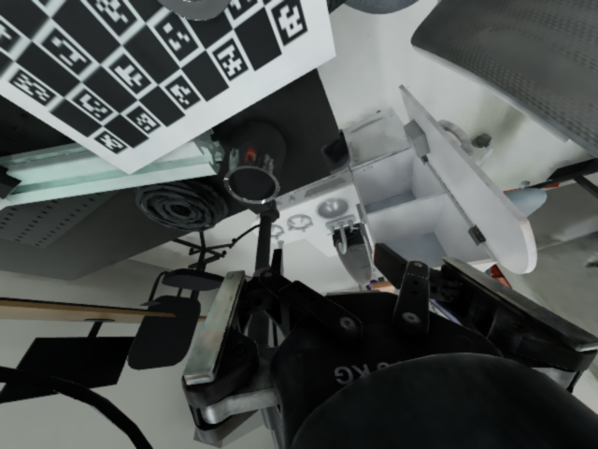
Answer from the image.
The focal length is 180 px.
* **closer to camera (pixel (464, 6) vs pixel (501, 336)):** pixel (501, 336)
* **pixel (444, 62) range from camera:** 7.0 in
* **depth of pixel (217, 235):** 73.9 in
